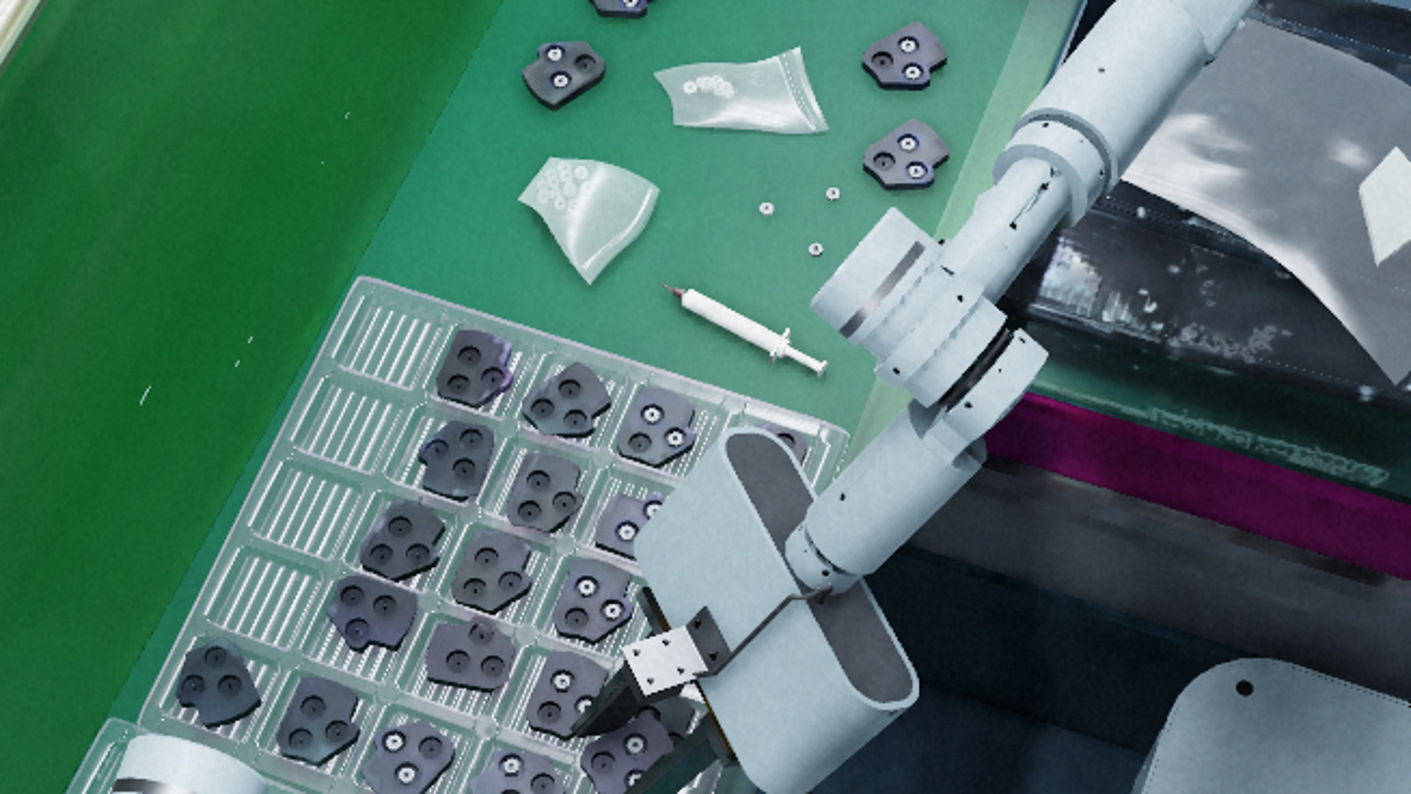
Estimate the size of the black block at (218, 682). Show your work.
Physical size: about 4.0 cm
Endpoints: (179, 701), (247, 670)
Size in the image = sqrt((247 - 179)^2 + (701 - 670)^2) = 75 px
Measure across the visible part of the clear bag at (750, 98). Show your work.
Physical size: about 8.4 cm
Endpoints: (673, 110), (810, 89)
Size in the image = sqrt((810 - 673)^2 + (110 - 89)^2) = 139 px
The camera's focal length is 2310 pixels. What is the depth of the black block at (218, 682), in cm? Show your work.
Distance = focal length * physical size / size in the image = 2310 * 4.0 / 75 = 123.2 cm
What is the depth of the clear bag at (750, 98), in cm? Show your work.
Distance = focal length * physical size / size in the image = 2310 * 8.4 / 139 = 139.6 cm
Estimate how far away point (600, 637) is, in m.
1.259
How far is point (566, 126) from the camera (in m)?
1.410
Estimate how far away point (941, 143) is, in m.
1.382
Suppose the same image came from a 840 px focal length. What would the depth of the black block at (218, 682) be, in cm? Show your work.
Distance = focal length * physical size / size in the image = 840 * 4.0 / 75 = 44.8 cm
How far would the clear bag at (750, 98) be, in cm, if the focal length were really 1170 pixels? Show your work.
Distance = focal length * physical size / size in the image = 1170 * 8.4 / 139 = 70.7 cm
